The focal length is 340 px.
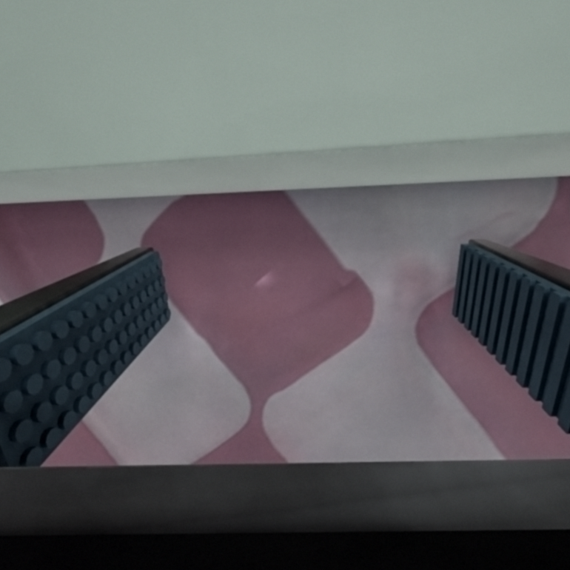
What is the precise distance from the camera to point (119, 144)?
0.260ft

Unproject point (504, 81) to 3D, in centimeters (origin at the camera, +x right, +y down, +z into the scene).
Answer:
(4.0, -3.7, 5.9)

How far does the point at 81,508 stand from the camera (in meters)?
0.025

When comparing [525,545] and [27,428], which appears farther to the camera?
[27,428]

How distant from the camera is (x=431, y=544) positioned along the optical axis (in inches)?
0.75

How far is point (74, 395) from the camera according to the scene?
0.216 feet

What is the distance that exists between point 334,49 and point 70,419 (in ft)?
0.274

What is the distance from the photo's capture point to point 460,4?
59 mm

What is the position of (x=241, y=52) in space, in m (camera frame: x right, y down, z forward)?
(-0.008, -0.047, 0.070)

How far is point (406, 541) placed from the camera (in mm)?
19

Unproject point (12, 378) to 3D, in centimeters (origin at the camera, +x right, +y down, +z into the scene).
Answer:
(-3.9, 1.4, 5.3)

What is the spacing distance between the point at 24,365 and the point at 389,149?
0.074 meters

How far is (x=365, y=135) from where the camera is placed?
0.066 m

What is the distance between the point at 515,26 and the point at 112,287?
3.67 inches

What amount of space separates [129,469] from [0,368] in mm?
36

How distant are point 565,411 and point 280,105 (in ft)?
0.252

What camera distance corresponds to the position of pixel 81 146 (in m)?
0.082

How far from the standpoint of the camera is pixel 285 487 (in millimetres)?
24

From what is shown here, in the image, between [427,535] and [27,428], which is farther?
[27,428]
